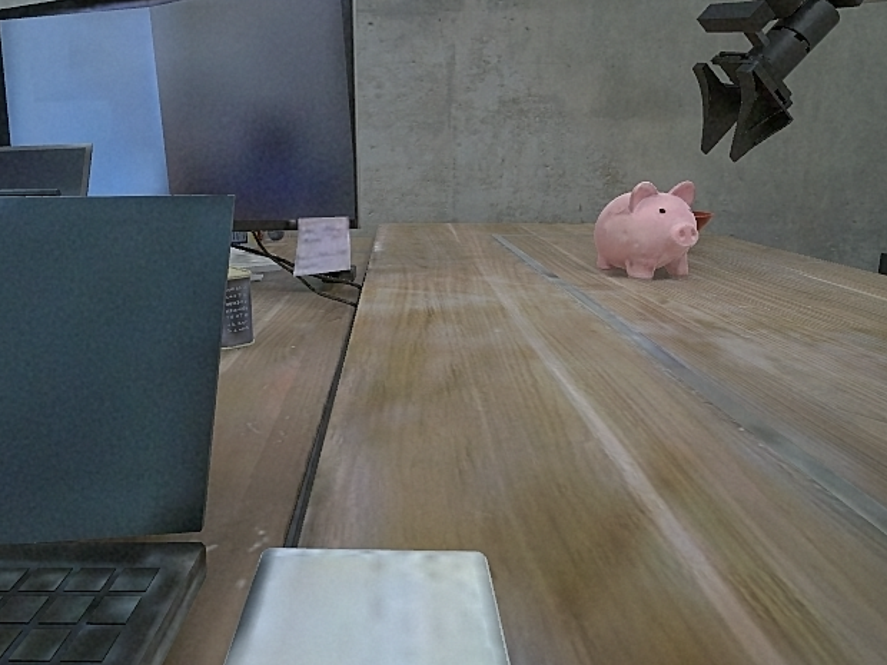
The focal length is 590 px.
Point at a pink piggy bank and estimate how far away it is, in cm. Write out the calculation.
Location: (663, 239)
Edges: (645, 181), (645, 278)
Apparent span = 278 − 181 = 97 px
True span ≈ 13.1 cm
Distance from the camera = focal length × true span ÷ apparent span = 590 × 13.1 ÷ 97 = 79.7 cm
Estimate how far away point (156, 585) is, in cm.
26.4
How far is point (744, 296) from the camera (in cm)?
70.7
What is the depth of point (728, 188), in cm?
143.8
